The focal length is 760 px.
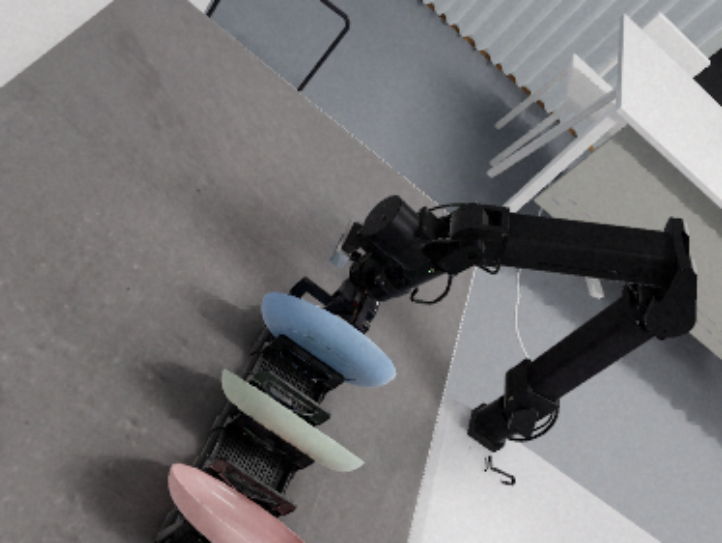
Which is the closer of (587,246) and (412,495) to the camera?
(587,246)

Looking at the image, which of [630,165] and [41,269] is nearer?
[41,269]

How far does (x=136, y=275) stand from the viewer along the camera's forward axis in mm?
967

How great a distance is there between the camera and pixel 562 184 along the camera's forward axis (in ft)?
8.909

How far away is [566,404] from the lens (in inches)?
106.51

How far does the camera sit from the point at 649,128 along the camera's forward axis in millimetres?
2414

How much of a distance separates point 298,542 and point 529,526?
451 mm

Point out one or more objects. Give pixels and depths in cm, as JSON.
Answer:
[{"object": "green plate", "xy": [234, 389], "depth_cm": 81.8}, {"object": "pink plate", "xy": [221, 524], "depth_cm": 68.3}, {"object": "blue plate", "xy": [358, 368], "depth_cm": 91.3}]

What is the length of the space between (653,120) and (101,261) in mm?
2033

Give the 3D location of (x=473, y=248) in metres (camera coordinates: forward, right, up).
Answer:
(0.879, 0.130, 0.026)

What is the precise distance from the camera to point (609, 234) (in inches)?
34.88

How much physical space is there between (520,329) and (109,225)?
2.034 m

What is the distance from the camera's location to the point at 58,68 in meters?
1.074

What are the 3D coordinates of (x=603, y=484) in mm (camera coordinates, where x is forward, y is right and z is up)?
(2588, 829, -729)

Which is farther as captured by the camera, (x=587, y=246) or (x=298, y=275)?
(x=298, y=275)

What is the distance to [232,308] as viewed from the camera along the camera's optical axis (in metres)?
1.034

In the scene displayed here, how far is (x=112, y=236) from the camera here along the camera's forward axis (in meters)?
0.978

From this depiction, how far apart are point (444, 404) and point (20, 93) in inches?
29.80
